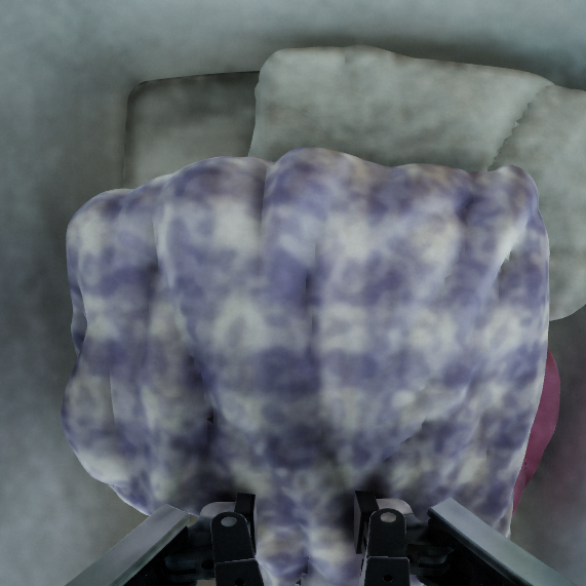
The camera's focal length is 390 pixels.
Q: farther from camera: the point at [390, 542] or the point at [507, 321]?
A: The point at [507, 321].
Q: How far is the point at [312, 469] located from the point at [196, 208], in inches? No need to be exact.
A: 4 in.
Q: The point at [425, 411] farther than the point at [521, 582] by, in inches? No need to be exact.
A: 2 in.
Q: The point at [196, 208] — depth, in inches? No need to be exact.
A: 4 in.
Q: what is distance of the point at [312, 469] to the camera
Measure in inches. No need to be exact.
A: 5 in.
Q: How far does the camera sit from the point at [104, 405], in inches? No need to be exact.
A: 5 in.
